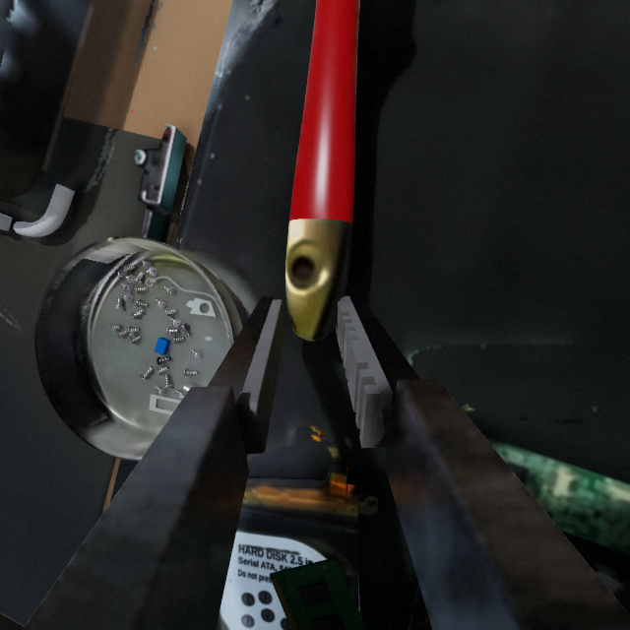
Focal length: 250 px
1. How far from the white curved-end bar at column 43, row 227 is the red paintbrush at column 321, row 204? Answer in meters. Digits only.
0.134
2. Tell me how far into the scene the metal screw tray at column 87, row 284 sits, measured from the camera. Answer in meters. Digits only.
0.115
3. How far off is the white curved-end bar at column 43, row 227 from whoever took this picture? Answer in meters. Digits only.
0.114
